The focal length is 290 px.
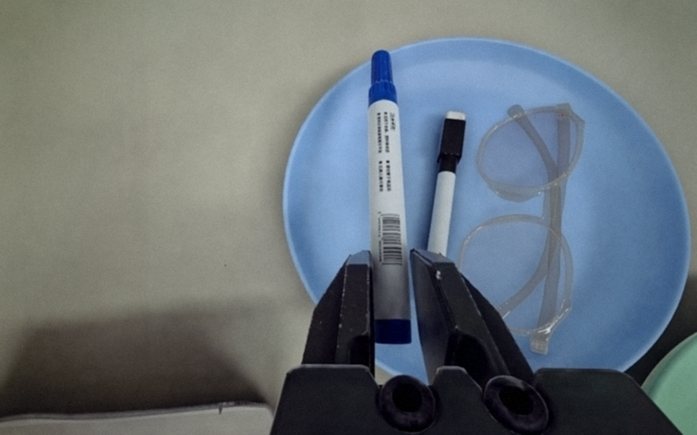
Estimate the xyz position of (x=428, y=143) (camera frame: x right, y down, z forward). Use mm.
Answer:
(48, -45, 177)

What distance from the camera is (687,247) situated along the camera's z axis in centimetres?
12.8

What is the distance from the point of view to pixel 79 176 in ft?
0.622

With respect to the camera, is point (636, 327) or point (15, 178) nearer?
point (636, 327)

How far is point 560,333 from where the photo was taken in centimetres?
13.7

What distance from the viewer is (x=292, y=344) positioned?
5.93 inches

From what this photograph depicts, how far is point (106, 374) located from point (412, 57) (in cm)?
24.5

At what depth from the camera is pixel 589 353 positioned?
126mm

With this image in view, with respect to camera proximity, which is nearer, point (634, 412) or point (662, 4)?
point (634, 412)

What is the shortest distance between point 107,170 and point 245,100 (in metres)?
0.100

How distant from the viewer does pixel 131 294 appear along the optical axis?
16.4 cm

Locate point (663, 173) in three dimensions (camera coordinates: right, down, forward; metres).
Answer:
(0.153, -0.021, 0.142)

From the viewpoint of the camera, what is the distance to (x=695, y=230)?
15.6 centimetres

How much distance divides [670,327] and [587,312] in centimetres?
4.5

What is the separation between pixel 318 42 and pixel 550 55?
0.148 m

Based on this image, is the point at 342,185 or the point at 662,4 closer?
the point at 342,185

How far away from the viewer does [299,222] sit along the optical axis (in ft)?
0.499

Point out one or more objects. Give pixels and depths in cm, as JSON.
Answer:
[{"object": "white marker", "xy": [395, 332], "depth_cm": 9.2}, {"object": "clear glasses", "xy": [530, 304], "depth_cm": 12.7}]
